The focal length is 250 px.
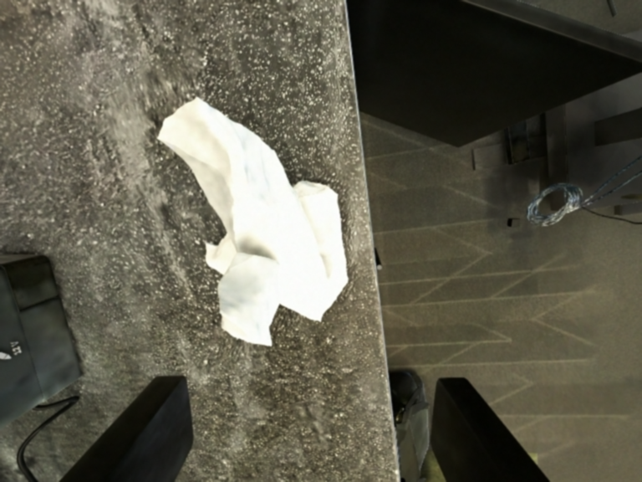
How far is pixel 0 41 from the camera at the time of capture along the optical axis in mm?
243

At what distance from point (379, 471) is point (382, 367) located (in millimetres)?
130

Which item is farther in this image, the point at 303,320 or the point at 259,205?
the point at 303,320

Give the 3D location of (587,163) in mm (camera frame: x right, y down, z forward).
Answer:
(870, -253, 828)

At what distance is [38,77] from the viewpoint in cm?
24.5

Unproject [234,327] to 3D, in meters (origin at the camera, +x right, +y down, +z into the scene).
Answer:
(-0.043, 0.043, 0.125)

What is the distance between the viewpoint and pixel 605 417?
1.098 metres

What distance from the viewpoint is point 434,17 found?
0.376 m

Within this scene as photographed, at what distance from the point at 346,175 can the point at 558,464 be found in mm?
1803

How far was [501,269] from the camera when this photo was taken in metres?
1.040

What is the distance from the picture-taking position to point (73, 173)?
0.854 ft

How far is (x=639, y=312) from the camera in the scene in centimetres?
99.5

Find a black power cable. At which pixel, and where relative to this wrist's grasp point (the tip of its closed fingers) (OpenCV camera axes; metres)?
(20, 461), offset (-0.360, 0.224, 0.235)

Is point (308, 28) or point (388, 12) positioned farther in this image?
point (388, 12)

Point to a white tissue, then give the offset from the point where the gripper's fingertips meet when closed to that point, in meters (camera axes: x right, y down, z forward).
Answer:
(265, 223), offset (-0.031, -0.053, 0.081)

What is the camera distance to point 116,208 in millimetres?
261

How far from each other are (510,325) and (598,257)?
16.18 inches

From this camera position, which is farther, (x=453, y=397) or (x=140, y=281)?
(x=140, y=281)

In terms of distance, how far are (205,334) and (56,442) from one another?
0.298 m
